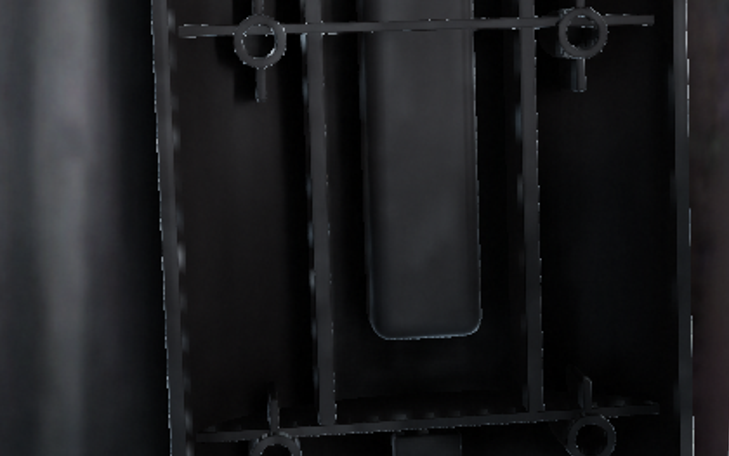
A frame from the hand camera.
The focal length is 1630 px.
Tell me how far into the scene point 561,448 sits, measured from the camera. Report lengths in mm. 147 mm or so.
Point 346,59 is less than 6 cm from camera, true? No
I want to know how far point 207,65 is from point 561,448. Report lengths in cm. They're about 4.7 cm apart.
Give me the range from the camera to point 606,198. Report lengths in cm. 14.4 cm, roughly.
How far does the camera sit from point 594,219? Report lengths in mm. Its depth is about 145 mm.
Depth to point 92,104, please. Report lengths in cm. It's 14.7 cm away.
